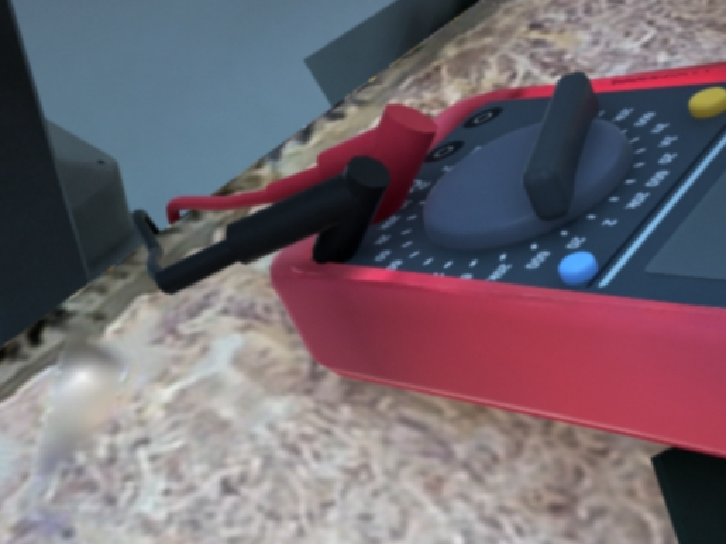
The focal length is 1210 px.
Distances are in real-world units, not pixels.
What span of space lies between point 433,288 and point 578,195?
3.1cm

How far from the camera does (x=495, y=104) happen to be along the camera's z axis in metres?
0.29

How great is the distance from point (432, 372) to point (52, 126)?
144.2cm

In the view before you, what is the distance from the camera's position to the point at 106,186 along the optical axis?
1.52m

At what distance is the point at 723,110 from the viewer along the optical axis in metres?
0.23

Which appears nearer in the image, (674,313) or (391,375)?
(674,313)

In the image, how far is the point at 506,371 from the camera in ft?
0.71

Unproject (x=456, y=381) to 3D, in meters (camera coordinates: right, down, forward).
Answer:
(0.018, 0.021, 0.230)

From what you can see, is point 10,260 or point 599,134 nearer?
point 599,134

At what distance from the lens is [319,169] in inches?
10.23

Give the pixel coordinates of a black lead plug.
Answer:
(322,205)

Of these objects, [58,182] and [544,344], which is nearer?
[544,344]

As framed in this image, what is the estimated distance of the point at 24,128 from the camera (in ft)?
3.84

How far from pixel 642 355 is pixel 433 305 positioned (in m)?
0.04

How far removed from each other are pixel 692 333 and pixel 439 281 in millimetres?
56

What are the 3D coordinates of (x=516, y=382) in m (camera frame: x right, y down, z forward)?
(0.027, 0.020, 0.216)

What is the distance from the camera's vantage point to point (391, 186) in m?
0.25

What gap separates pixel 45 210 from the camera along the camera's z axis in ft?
4.07
